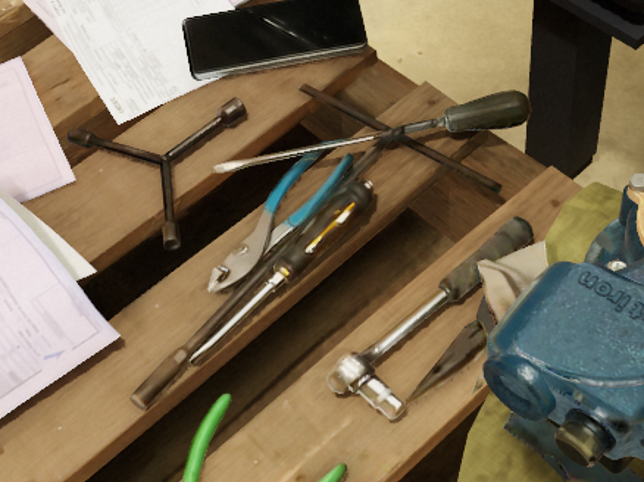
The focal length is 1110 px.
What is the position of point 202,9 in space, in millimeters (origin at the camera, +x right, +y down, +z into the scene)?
(-113, -218, 1045)

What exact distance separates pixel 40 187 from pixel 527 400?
0.501 meters

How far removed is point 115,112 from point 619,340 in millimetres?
550

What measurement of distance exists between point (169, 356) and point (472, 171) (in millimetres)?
281

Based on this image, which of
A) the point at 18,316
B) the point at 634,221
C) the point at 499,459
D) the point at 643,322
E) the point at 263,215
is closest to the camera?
the point at 643,322

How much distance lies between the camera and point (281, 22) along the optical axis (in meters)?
1.012

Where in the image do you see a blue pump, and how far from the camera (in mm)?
[613,381], 565 mm

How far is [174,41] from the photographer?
1.024m

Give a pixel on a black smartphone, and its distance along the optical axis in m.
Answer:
[331,15], 1.010 m

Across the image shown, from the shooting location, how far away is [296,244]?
2.783ft

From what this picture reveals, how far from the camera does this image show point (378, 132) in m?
0.900

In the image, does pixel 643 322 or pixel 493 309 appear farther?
pixel 493 309

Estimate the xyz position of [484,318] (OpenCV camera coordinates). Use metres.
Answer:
(0.118, 0.056, 0.810)

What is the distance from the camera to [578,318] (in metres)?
0.588

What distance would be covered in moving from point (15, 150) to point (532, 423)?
0.503m

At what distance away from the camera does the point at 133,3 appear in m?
1.059

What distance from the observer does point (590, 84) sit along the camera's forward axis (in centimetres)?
111.6

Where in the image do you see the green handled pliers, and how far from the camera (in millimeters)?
(338, 472), 753 millimeters

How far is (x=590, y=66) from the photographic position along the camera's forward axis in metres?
1.092

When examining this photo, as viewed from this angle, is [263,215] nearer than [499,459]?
No

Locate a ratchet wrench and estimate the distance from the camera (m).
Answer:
(509,235), 0.835 m
